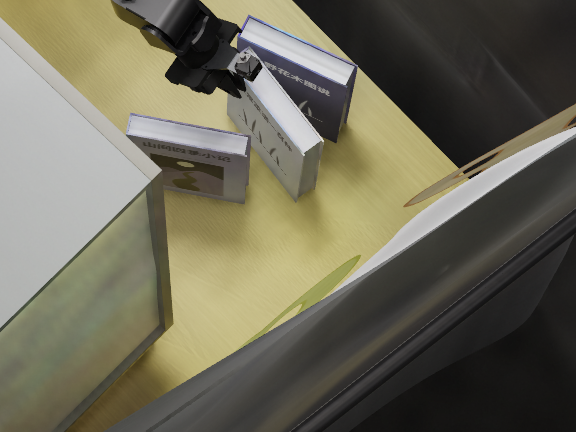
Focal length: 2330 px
The book at (x=200, y=149) to pixel (x=2, y=383), how far?
1) 1 foot
2) 4 feet
3) 2 feet
3
Which one is less deep in the scene, the book at (x=200, y=149) or pixel (x=32, y=241)?
1) pixel (x=32, y=241)
2) the book at (x=200, y=149)
1
dist pixel (x=119, y=308) to pixel (x=4, y=344)?
1) 1 foot
2) 2 feet
1
What is the distance between the camera and pixel (x=4, y=163)?
1) 5 feet
2) 8 feet
2
Pixel (x=2, y=383) is how far from the camera?
1) 15 feet
2) 9 feet
2
From the camera's point of view, is pixel (x=119, y=308) more than 23 feet away?
1) No
2) Yes
1
Give me the depth of pixel (x=12, y=211).
1) 13 feet
2) 8 feet
3) 5 feet
2
